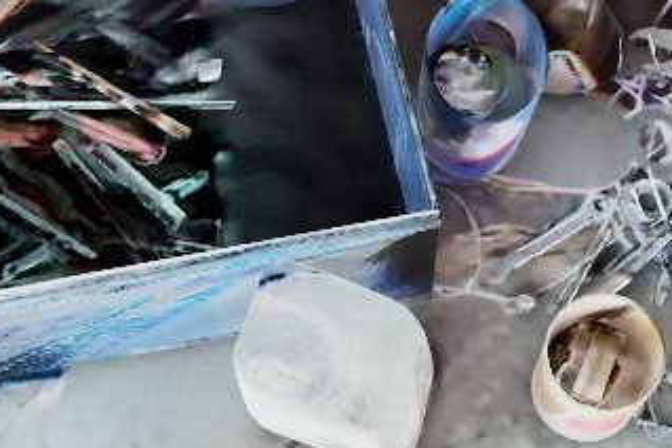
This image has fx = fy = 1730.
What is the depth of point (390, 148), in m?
1.46
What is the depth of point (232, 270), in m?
1.27
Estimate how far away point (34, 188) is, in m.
1.43
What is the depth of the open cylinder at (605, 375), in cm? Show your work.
Actual size ≈ 9.0 cm
Endpoints: (549, 326), (640, 406)
Apparent size = √((640 − 549)² + (406 − 326)²) = 121 px
Distance from the camera = focal length × actual size ÷ apparent size = 1730 × 9.0 ÷ 121 = 128.7 cm
